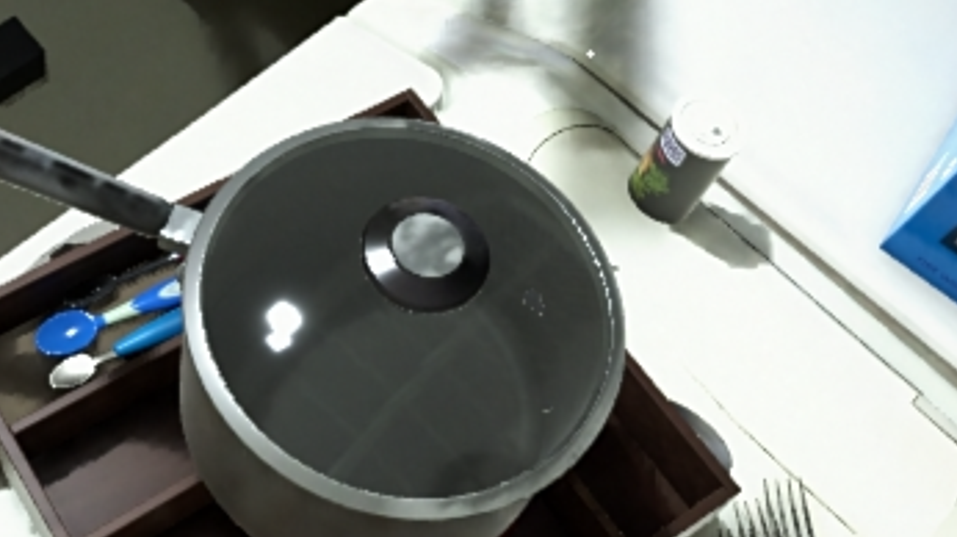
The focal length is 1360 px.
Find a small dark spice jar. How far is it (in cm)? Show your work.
Location: (701, 125)
Endpoints: (658, 135), (714, 179)
Size in the image = sqrt((714 - 658)**2 + (179 - 135)**2) = 71 px
True size ~ 4.0 cm
Depth = focal length * true size / size in the image = 1360 * 4.0 / 71 = 76.6 cm
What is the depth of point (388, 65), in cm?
92.5
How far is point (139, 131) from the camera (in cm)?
187.8
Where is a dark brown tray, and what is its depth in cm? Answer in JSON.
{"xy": [131, 447], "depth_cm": 71.1}
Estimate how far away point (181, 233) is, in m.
0.61
